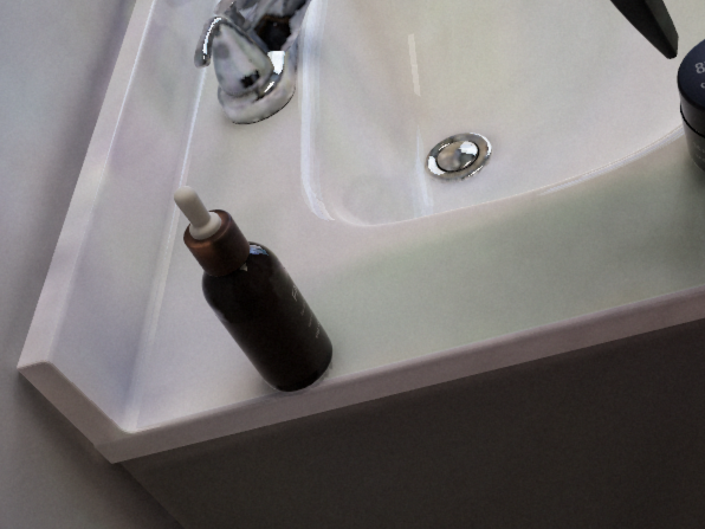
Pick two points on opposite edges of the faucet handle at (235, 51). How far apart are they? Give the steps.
Physical size ~ 3.4 cm
Edges: (215, 74), (249, 36)
Size in pixels = sqrt((249 - 215)**2 + (74 - 36)**2) = 51 px
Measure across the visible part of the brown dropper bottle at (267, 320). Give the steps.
Physical size ~ 3.7 cm
Edges: (236, 342), (303, 297)
Size in pixels = sqrt((303 - 236)**2 + (342 - 297)**2) = 81 px
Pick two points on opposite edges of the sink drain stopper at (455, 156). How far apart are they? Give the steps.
Physical size ~ 3.3 cm
Edges: (439, 165), (476, 146)
Size in pixels = sqrt((476 - 439)**2 + (165 - 146)**2) = 42 px
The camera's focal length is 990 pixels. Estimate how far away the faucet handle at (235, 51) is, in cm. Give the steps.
Depth = focal length * physical size / size in pixels = 990 * 3.4 / 51 = 66.0 cm
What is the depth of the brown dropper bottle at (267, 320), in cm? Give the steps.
Depth = focal length * physical size / size in pixels = 990 * 3.7 / 81 = 45.2 cm
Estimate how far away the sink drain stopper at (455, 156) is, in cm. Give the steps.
Depth = focal length * physical size / size in pixels = 990 * 3.3 / 42 = 77.8 cm
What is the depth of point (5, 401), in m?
0.445
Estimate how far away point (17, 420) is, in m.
0.450
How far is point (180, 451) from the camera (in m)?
0.512
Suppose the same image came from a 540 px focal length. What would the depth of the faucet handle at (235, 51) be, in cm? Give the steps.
Depth = focal length * physical size / size in pixels = 540 * 3.4 / 51 = 36.0 cm
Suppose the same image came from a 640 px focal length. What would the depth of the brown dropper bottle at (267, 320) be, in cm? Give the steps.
Depth = focal length * physical size / size in pixels = 640 * 3.7 / 81 = 29.2 cm
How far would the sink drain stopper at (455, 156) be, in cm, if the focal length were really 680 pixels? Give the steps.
Depth = focal length * physical size / size in pixels = 680 * 3.3 / 42 = 53.4 cm
